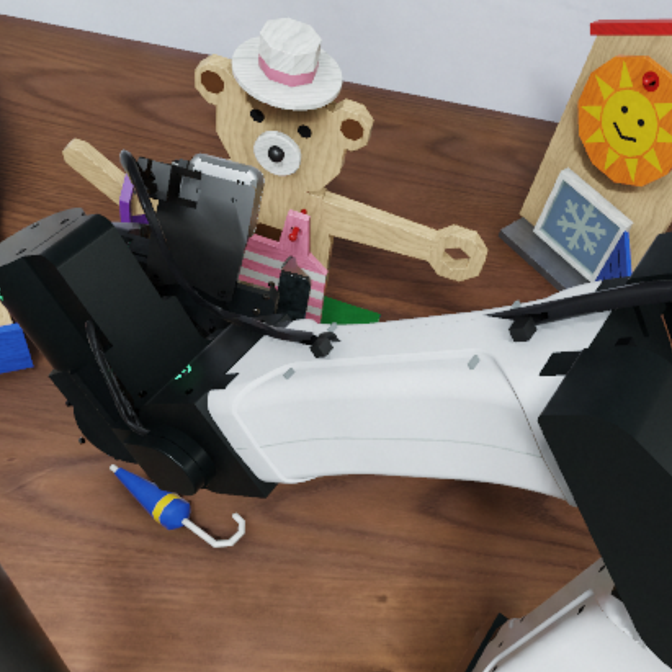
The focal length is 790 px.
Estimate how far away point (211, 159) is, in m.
0.452
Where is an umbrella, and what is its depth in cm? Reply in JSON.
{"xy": [161, 501], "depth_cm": 61.5}
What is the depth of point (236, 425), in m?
0.336
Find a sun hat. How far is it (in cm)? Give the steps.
Position in the image: (286, 66)
Edge pixels: (256, 99), (321, 42)
Apparent size = √((321 − 256)² + (99 − 42)²) = 86 px
Real size ≈ 5.6 cm
Distance = focal length × real size / apparent size = 790 × 5.6 / 86 = 51.4 cm
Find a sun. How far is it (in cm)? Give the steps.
Position in the image: (625, 149)
Edge pixels: (633, 56), (633, 184)
Apparent size = 184 − 56 = 128 px
Real size ≈ 11.1 cm
Distance = focal length × real size / apparent size = 790 × 11.1 / 128 = 68.5 cm
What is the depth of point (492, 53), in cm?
94.3
